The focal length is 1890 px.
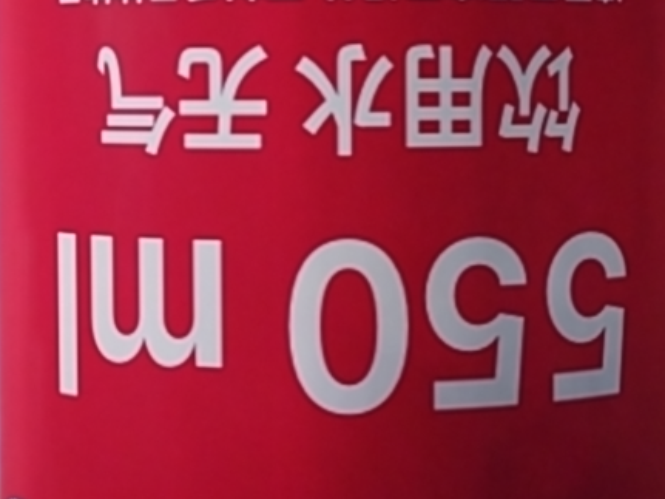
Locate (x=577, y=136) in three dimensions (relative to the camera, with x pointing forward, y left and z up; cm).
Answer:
(13.9, -1.8, 0.8)

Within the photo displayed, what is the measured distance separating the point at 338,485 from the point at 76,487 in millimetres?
22

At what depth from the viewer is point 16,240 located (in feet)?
0.498

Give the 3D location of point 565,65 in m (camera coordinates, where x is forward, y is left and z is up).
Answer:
(0.138, -0.017, 0.014)

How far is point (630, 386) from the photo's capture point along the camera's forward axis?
144 mm

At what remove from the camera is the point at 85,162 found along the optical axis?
0.143 meters

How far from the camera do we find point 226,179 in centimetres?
13.7

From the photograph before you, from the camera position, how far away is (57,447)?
14.8cm

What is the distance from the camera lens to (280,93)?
0.135m

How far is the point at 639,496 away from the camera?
146 mm

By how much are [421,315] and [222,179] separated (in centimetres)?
1.7

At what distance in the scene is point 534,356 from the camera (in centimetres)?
13.9

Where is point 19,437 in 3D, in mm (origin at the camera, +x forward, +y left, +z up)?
(153, 25, -15)

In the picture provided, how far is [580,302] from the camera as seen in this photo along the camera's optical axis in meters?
0.141

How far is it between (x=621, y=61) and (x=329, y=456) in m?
0.037
